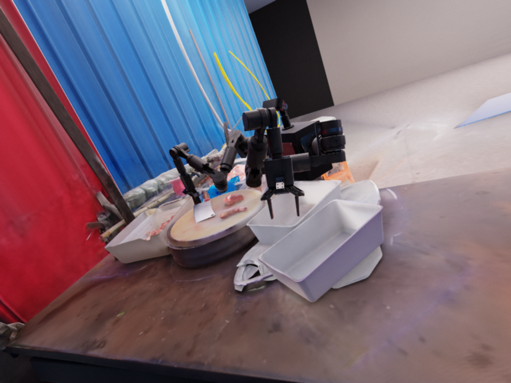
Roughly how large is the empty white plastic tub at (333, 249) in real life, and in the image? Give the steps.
True size ≈ 33.8 cm
Opposite edges: (282, 282), (374, 204)
Apparent size = sqrt((374 - 282)^2 + (282 - 204)^2) = 121 px
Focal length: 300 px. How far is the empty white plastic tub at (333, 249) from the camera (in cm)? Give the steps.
Distance = focal length * true size / apparent size = 300 * 33.8 / 121 = 83.8 cm
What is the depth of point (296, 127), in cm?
154.4
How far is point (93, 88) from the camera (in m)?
1.940
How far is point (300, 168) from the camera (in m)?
1.212
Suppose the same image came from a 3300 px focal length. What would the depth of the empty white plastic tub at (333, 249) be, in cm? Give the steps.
Distance = focal length * true size / apparent size = 3300 * 33.8 / 121 = 921.8 cm
